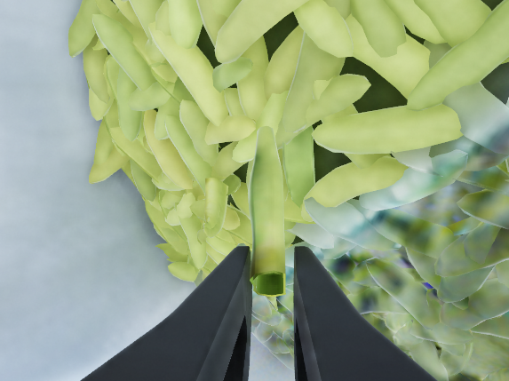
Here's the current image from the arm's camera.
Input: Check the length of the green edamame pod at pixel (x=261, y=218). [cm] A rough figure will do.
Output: 4cm.
